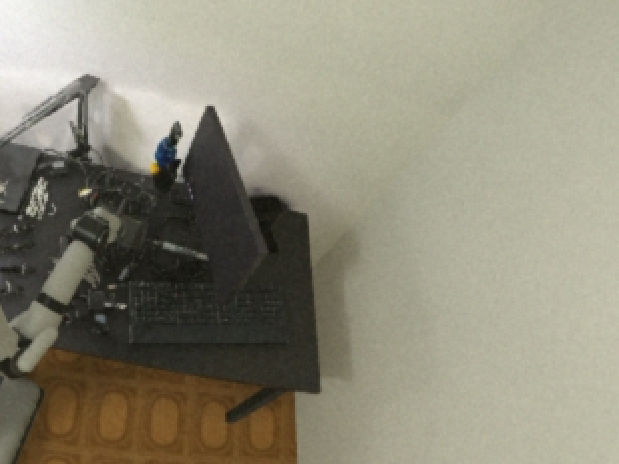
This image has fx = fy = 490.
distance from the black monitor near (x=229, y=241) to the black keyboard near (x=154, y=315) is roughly 31 centimetres
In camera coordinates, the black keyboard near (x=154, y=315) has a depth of 122 centimetres.
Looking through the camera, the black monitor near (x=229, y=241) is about 114 centimetres away.
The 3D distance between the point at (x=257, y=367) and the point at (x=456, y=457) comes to 59 centimetres.
